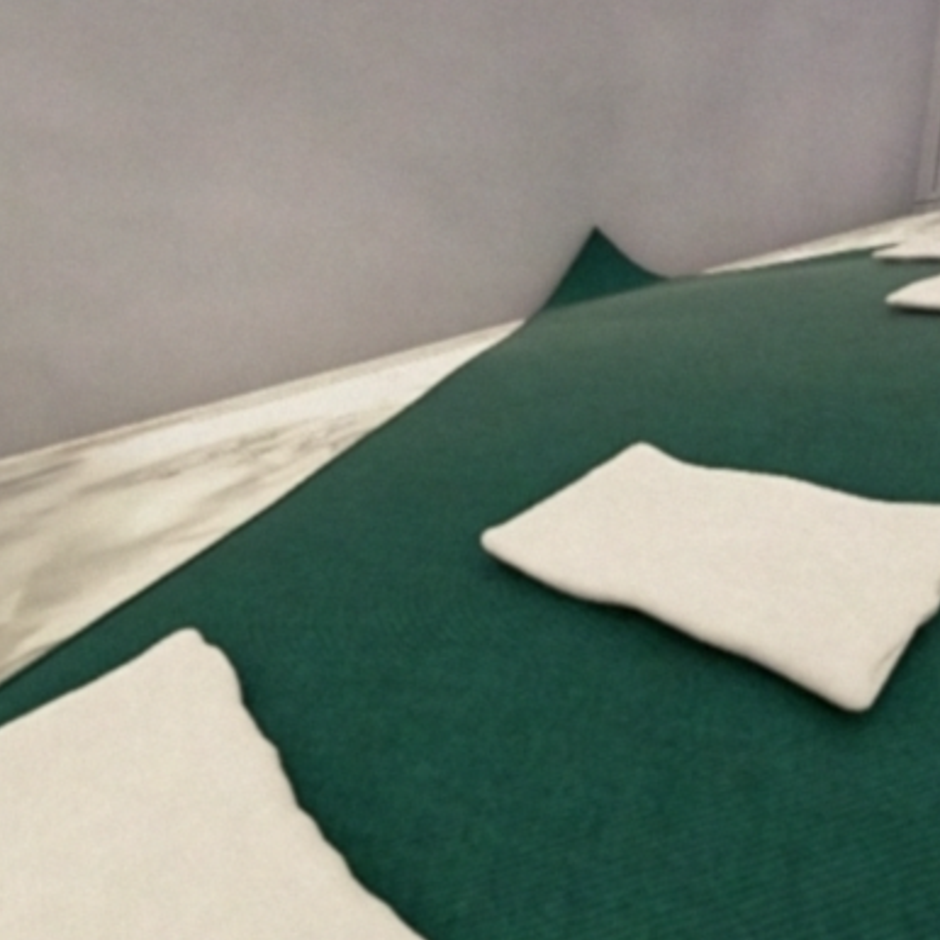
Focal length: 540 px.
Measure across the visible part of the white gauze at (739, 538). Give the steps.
True size ≈ 6.5 cm
Edge pixels: (587, 475), (927, 616)
Size in the image = √((927 − 587)² + (616 − 475)²) = 368 px
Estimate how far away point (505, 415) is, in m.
0.195
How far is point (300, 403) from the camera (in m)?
0.274
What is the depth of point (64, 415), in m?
0.284
